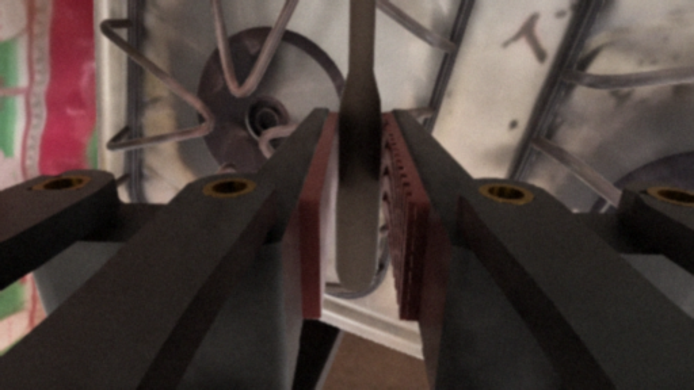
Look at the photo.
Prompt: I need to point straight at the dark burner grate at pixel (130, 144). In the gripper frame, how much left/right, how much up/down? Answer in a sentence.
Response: Aligning the claw with the dark burner grate at pixel (130, 144) in the end effector's frame takes 14.3 cm to the left and 3.4 cm down.

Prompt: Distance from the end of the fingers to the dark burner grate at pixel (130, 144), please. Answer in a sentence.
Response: The distance separating the dark burner grate at pixel (130, 144) from the fingertips is 19.5 cm.

